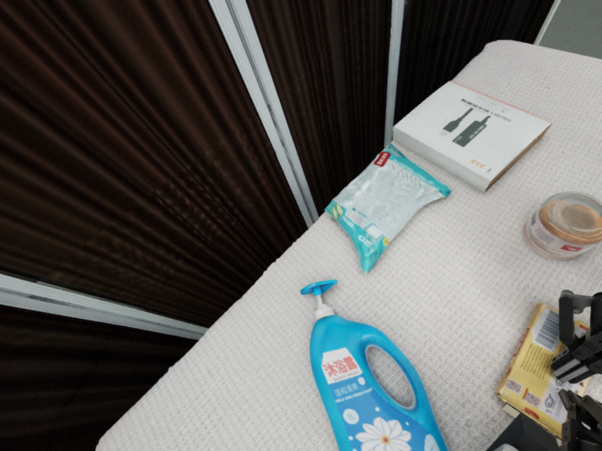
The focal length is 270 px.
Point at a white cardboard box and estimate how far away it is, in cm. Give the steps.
Position in the image: (448, 120)
Edge pixels: (422, 102), (519, 159)
Size in pixels = √((519 − 422)² + (159 − 102)²) = 113 px
Physical size ≈ 21.8 cm
Distance from the camera = focal length × physical size ÷ size in pixels = 270 × 21.8 ÷ 113 = 52.1 cm
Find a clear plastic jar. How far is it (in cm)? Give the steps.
Position in the image: (560, 225)
Edge pixels: (564, 192), (564, 255)
Size in pixels = 255 − 192 = 63 px
Physical size ≈ 9.5 cm
Distance from the camera = focal length × physical size ÷ size in pixels = 270 × 9.5 ÷ 63 = 40.7 cm
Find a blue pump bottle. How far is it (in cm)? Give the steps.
Position in the image: (370, 411)
Edge pixels: (318, 391), (406, 357)
Size in pixels = √((406 − 318)² + (391 − 357)²) = 94 px
Physical size ≈ 12.8 cm
Distance from the camera = focal length × physical size ÷ size in pixels = 270 × 12.8 ÷ 94 = 36.8 cm
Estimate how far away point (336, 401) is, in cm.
35.3
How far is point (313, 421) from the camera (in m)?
0.40
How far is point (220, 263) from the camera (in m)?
0.77
